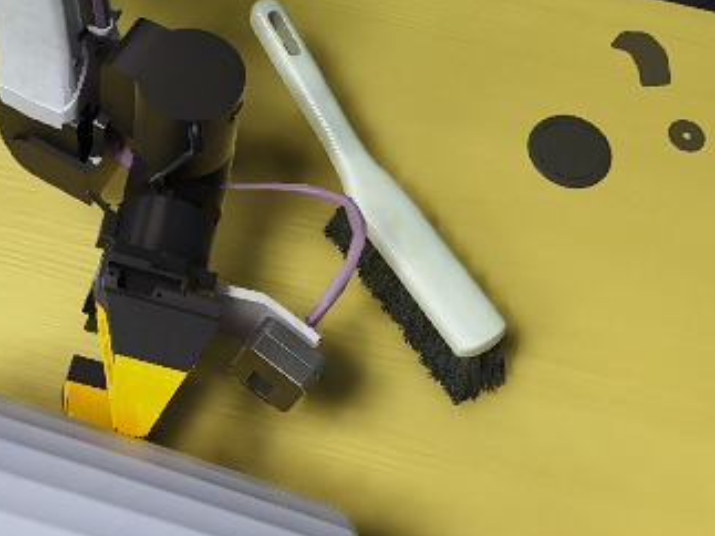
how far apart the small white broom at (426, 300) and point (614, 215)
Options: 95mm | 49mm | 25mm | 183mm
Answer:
183mm
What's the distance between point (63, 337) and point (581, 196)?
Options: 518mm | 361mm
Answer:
361mm
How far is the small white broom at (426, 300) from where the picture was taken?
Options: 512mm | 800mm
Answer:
800mm
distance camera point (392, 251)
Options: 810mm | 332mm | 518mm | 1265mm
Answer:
810mm
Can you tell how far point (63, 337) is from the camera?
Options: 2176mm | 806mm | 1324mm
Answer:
806mm
